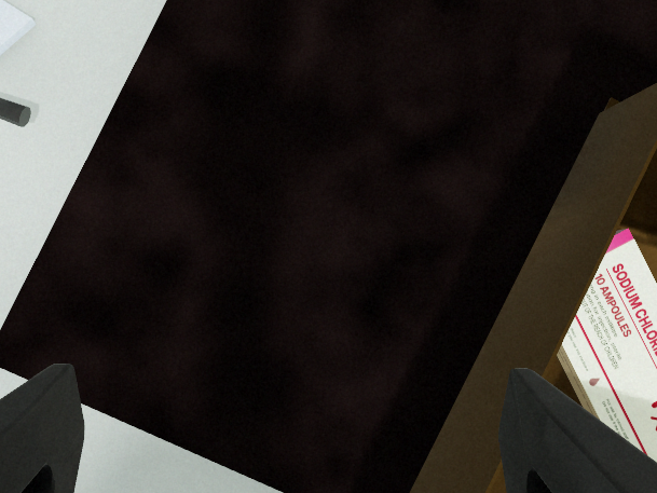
Prompt: What's the camera's distance to pixel (610,282)?
Response: 27.9 inches or so.

Prompt: What distance separates pixel (69,367) from the camera?
Response: The depth is 4.3 inches.

Prompt: Which is nearest the camera out of pixel (571,454) and pixel (506,449)?
Response: Pixel (571,454) is in front.

Prompt: Pixel (523,309) is how far from the camera?
Response: The depth is 26.4 inches.

